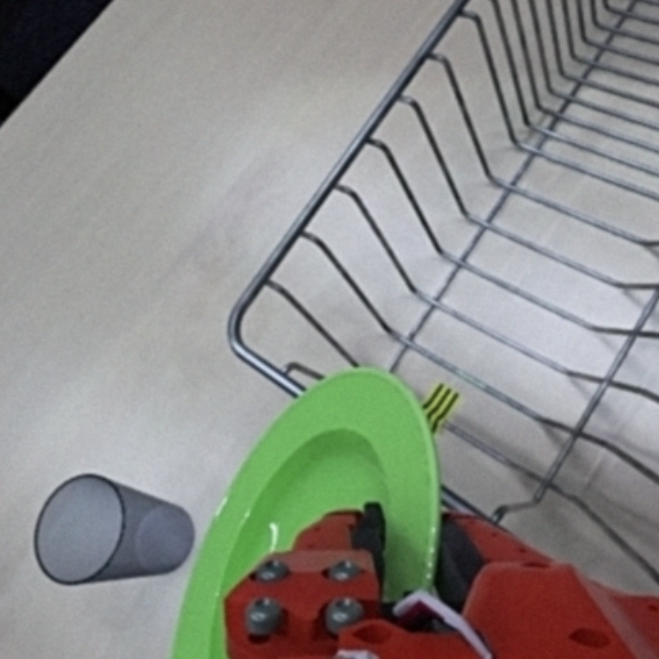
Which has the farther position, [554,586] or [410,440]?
[410,440]

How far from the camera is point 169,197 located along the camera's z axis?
43.0 centimetres

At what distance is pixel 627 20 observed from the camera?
1.197ft

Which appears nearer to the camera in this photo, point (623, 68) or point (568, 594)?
point (568, 594)

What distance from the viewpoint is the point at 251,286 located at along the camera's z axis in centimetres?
26.5

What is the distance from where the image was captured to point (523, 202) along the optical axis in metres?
0.345

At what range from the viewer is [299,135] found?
0.413m

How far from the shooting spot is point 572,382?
30.4cm

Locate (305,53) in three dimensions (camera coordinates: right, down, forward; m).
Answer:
(-0.016, -0.191, 0.438)

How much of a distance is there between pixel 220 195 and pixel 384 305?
0.464ft

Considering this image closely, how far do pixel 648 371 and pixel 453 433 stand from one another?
9.5cm

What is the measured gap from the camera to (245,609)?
0.084 meters

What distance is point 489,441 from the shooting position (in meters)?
0.307

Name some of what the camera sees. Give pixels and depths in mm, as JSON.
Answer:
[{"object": "transparent cup", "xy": [90, 515], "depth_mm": 317}, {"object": "metal dish rack", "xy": [336, 174], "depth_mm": 272}]

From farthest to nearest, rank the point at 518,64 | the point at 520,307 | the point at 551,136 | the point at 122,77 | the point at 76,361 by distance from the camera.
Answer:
1. the point at 122,77
2. the point at 76,361
3. the point at 518,64
4. the point at 551,136
5. the point at 520,307

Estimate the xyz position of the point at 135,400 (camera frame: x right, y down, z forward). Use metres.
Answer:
(-0.113, 0.041, 0.380)

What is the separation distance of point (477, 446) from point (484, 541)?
0.569ft

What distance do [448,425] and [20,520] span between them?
251mm
